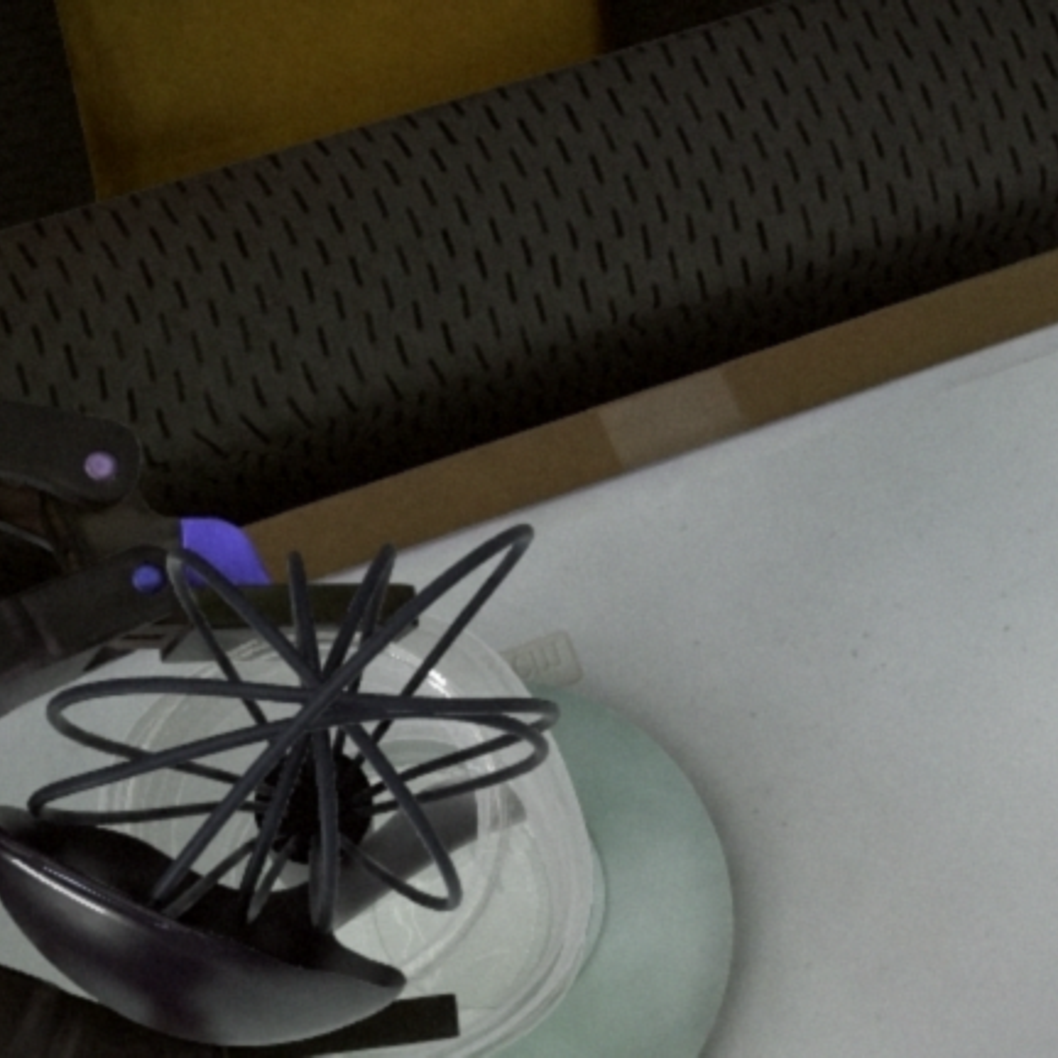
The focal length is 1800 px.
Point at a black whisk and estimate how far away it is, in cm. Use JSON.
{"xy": [324, 789], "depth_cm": 19.9}
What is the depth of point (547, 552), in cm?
59.2
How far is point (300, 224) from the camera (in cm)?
68.5
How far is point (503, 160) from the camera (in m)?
0.70
